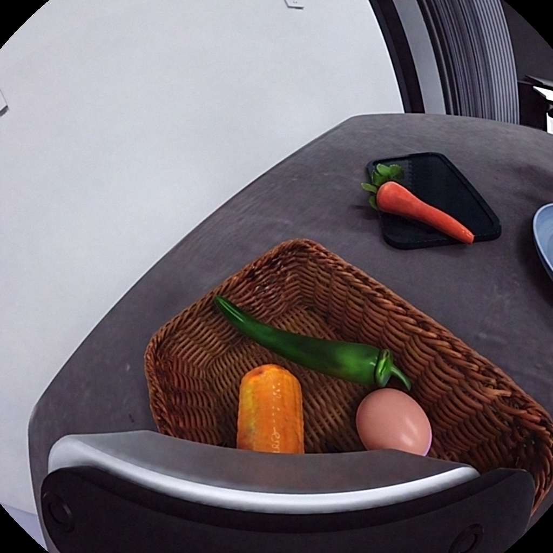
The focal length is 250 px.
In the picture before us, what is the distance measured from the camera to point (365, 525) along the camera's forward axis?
0.041 ft

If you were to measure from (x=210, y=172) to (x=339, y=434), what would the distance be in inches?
20.95

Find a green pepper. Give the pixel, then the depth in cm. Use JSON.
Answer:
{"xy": [342, 365], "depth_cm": 15.5}

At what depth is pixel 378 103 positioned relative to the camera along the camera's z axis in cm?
88.7

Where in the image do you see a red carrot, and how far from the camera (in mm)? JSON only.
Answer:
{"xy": [390, 203], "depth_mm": 270}

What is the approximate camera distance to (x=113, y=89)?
29.7cm

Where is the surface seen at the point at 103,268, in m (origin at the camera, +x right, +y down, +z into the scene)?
(-0.340, -0.015, 0.402)

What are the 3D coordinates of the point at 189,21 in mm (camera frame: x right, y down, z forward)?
(-196, -578, 317)

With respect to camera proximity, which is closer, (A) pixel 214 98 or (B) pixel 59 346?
(B) pixel 59 346

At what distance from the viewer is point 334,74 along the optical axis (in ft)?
2.152

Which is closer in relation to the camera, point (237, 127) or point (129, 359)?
point (129, 359)

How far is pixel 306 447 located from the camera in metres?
0.148

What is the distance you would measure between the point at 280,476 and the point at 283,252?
0.217 metres

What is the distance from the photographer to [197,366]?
0.227 meters

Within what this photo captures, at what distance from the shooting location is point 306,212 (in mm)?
387

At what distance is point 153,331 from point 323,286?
258mm

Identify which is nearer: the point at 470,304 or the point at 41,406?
the point at 470,304

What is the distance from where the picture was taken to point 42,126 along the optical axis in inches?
9.15

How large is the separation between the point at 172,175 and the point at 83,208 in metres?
0.192
